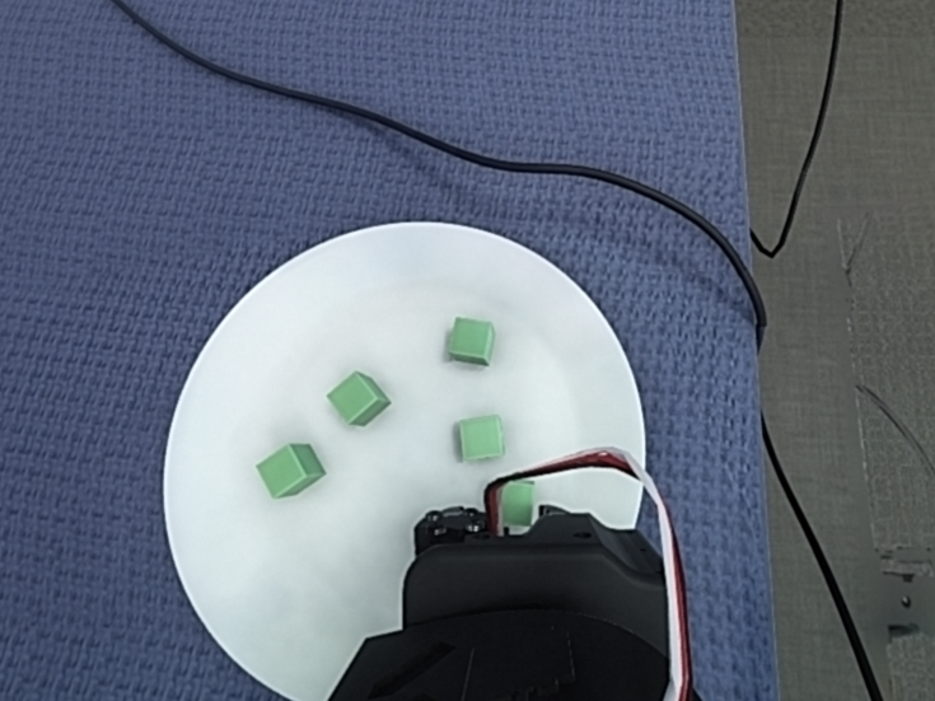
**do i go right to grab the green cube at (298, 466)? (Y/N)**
N

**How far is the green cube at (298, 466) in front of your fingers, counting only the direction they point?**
around 2.2 centimetres

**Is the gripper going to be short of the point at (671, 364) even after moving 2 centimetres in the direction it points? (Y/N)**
Y

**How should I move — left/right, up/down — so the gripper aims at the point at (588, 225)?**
right 4.5 centimetres and up 14.9 centimetres

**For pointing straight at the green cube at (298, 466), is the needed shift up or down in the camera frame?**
up

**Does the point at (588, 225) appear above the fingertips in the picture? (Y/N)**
Y

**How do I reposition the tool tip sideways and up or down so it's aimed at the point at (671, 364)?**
right 8.8 centimetres and up 6.5 centimetres

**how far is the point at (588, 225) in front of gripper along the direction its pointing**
around 6.5 centimetres

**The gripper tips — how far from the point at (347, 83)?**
around 29.2 centimetres

